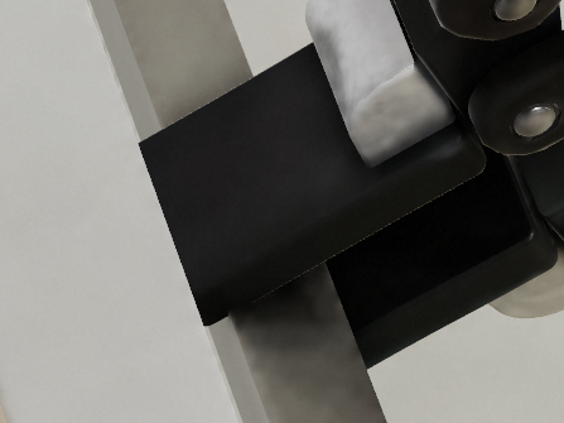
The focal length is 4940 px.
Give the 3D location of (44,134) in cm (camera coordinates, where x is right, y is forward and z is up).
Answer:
(-2.2, 44.8, 0.7)

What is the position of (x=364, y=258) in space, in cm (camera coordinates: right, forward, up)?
(0.9, 54.1, -0.5)

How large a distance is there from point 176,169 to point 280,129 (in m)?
0.013

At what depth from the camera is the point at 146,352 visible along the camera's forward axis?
1.420 feet

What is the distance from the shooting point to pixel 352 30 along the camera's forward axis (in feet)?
1.686

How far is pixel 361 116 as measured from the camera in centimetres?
51.2

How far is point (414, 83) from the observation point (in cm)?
51.1

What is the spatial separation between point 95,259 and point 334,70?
0.082m

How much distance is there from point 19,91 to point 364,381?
0.082 metres

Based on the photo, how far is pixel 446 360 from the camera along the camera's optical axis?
3.366 feet

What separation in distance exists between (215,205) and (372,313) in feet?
0.076

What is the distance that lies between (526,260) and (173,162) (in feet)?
0.131

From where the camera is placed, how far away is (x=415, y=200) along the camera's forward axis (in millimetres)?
521

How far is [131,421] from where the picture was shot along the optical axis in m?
0.428

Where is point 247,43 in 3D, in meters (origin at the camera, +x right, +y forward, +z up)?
(-0.006, 0.929, 0.032)

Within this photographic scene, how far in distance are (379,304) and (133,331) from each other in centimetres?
10.5

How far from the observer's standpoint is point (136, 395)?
0.430 meters

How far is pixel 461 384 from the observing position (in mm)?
1034
